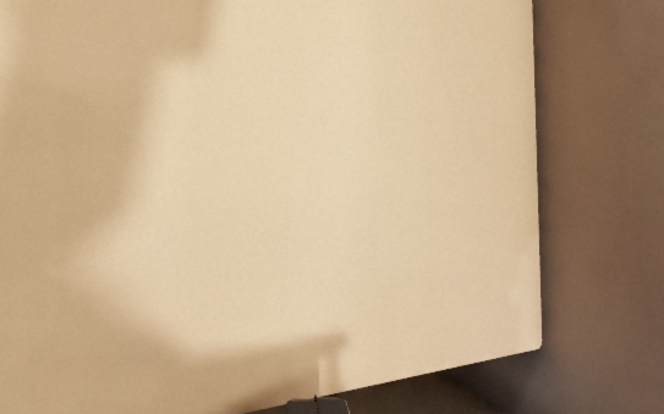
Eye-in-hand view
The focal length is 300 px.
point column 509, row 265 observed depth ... 15.7 cm
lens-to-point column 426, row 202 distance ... 13.3 cm
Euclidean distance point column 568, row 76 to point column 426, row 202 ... 9.4 cm
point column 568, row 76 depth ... 15.6 cm
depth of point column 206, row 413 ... 9.2 cm
